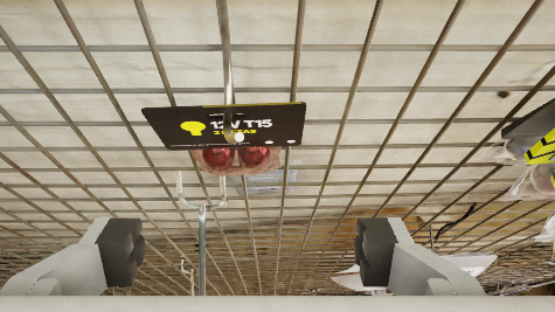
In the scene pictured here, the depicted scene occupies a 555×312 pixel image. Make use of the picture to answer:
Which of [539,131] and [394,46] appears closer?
[394,46]

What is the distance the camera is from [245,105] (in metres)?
0.14

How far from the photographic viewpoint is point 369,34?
0.444 feet

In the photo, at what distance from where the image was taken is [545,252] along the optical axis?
19.05 inches

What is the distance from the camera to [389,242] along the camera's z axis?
12.8cm

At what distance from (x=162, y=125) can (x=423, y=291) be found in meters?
0.10

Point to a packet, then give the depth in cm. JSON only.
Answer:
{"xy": [259, 123], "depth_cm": 15.4}

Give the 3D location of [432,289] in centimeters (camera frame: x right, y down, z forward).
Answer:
(4.1, 3.5, 10.8)

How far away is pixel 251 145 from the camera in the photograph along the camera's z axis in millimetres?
175

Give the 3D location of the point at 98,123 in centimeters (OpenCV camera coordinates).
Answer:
(-8.1, -1.5, 18.2)

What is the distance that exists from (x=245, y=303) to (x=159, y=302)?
0.02 metres

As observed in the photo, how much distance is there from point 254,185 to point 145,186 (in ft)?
0.22

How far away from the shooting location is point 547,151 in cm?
16.8

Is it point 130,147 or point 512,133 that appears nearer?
point 512,133

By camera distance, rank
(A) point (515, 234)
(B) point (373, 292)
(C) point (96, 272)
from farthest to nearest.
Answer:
1. (B) point (373, 292)
2. (A) point (515, 234)
3. (C) point (96, 272)

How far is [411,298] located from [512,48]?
0.331ft

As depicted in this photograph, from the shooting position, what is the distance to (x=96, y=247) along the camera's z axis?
0.12 metres

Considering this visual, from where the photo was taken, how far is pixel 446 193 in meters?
0.28
